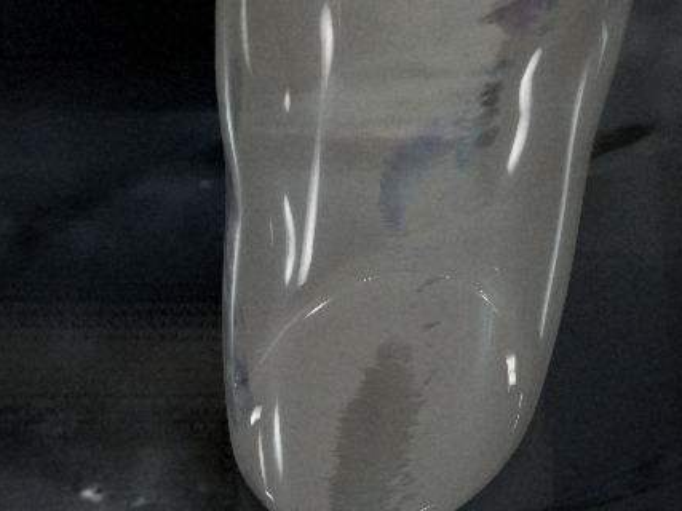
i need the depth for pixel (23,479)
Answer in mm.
From the viewpoint of this photo, pixel (23,479) is 662 millimeters away.
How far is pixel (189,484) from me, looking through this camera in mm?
The distance from the camera to pixel (189,484) comes out to 661 millimeters.
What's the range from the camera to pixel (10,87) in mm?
The depth at pixel (10,87) is 711 millimeters.
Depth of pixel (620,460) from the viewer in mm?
Pixel (620,460) is at a depth of 660 millimeters.
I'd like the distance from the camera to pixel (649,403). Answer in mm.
Pixel (649,403) has a depth from the camera of 667 millimeters.
